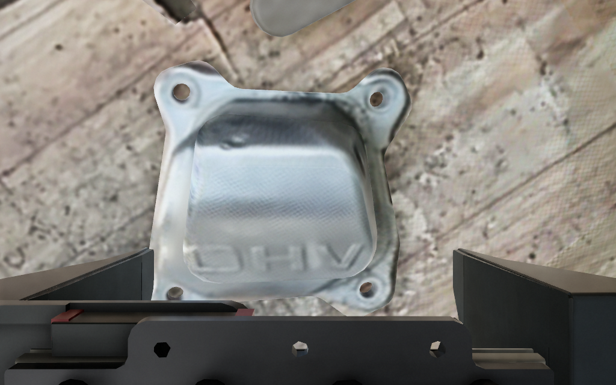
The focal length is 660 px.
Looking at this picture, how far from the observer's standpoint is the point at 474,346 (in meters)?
0.17

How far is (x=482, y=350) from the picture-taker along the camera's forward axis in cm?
10.5

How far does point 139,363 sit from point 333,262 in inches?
6.17

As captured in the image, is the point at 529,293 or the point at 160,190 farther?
the point at 160,190

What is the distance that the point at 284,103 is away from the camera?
252mm

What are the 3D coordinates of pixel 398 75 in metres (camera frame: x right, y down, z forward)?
(0.035, -0.046, 0.258)

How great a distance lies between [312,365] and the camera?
0.10 meters

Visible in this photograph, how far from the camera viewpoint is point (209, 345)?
96mm

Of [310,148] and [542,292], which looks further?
[310,148]

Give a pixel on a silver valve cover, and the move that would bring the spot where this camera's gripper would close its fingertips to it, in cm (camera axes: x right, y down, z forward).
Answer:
(242,188), offset (-2.2, -3.2, 4.2)

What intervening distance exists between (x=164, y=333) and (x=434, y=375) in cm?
4.0

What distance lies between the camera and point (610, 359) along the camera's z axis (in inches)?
4.48

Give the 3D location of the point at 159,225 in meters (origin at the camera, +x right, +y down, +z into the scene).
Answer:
(-0.057, 0.013, 0.256)

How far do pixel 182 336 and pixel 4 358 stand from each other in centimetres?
3.5

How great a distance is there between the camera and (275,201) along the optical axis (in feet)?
0.78

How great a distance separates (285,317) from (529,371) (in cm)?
3.6

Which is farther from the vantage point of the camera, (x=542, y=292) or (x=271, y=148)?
(x=271, y=148)

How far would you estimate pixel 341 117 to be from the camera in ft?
0.84
